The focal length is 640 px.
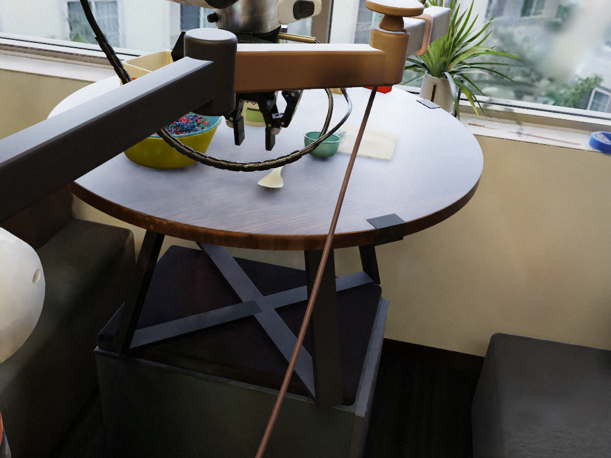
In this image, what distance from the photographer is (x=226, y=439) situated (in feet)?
4.343

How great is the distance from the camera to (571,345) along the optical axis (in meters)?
1.743

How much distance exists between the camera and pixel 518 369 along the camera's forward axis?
64.86 inches

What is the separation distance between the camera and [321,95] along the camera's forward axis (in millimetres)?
1331

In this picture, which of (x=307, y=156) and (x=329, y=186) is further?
(x=307, y=156)

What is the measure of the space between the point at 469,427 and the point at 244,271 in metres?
0.930

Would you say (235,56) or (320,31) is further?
(320,31)

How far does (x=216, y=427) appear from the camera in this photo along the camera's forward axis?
131.4 centimetres

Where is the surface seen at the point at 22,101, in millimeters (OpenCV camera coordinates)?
(-882, -397, 2009)

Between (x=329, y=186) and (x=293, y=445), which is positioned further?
(x=293, y=445)

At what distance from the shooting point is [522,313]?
2.014 metres

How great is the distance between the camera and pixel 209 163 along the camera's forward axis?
2.290 feet

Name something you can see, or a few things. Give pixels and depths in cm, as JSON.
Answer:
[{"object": "potted green plant", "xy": [434, 58], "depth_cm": 172.0}, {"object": "off-white spoon", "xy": [275, 181], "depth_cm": 96.4}, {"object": "blue tape roll", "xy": [601, 147], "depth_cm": 170.2}]

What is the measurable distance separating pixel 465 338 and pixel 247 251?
768mm

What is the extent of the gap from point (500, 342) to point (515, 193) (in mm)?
419

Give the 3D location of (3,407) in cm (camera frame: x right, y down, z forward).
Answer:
(-67.5, 40.0, 144.3)

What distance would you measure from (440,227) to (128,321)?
41.00 inches

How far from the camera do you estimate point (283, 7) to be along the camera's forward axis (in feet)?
2.479
